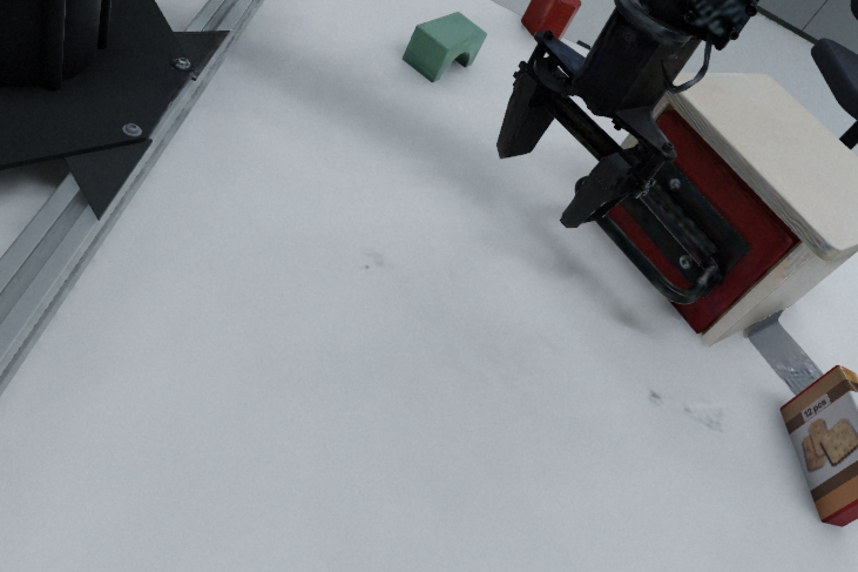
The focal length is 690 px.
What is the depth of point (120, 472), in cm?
24.1
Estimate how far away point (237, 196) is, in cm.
34.8
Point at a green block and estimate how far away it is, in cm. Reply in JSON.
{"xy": [423, 45], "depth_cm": 49.2}
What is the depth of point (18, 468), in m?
0.228
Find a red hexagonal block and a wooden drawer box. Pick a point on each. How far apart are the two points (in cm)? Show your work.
Red hexagonal block: pixel (551, 11), depth ≈ 61.9 cm
Wooden drawer box: pixel (764, 156), depth ≈ 41.0 cm
Gap in the image plane ≈ 20.1 cm
Depth gap = 61.9 − 41.0 = 20.9 cm
Straight-line distance = √(gap in the image plane² + depth gap²) = √(20.1² + 20.9²) = 29.0 cm
